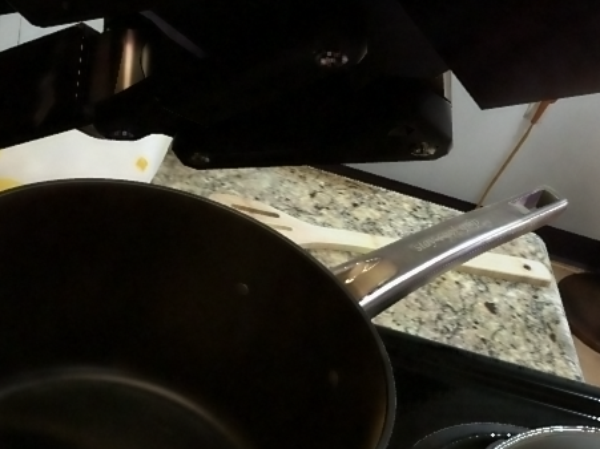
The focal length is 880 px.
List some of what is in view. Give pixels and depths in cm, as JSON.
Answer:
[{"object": "saucepan", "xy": [148, 377], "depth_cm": 42.4}]

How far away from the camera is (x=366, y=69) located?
0.159m

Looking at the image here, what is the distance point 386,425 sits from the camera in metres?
0.294

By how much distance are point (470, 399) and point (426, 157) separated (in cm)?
35.9

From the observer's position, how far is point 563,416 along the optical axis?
20.93 inches

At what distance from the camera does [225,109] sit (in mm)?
158

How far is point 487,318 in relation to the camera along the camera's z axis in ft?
2.262

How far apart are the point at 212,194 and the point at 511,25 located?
0.600 m

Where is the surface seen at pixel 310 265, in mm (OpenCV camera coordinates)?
(4, 17, 361)

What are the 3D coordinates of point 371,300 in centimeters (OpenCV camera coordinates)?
(3.0, 3.3, 38.1)

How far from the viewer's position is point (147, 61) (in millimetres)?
179

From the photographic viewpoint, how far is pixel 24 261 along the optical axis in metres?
0.359

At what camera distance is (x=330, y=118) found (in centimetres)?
18.4
